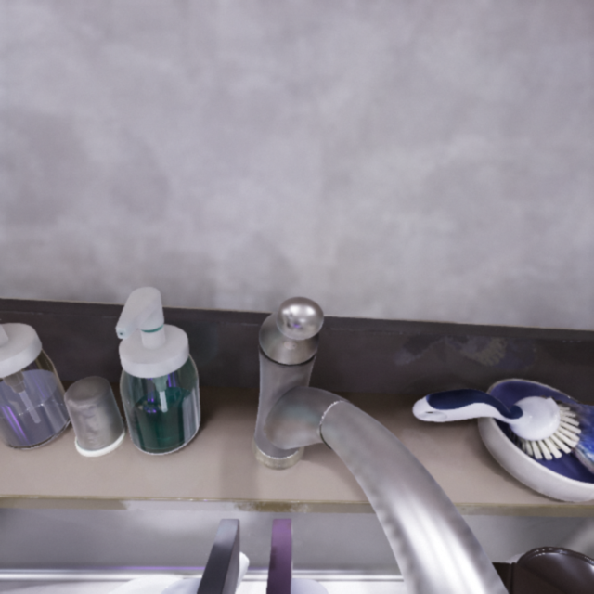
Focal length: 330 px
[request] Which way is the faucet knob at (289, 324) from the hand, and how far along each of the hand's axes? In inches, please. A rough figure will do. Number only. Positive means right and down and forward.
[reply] [0, -3, 2]
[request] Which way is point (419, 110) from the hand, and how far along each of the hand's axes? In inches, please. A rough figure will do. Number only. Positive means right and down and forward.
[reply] [5, -10, 6]
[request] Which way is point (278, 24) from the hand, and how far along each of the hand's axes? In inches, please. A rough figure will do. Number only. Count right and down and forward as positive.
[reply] [0, -11, 4]
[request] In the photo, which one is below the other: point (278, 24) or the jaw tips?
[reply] the jaw tips
